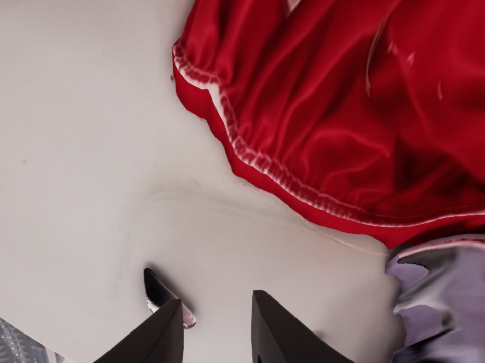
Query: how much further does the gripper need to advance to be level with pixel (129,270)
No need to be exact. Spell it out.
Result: nine centimetres
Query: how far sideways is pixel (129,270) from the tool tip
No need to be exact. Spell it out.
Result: five centimetres left
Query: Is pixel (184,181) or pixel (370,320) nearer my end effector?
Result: pixel (184,181)
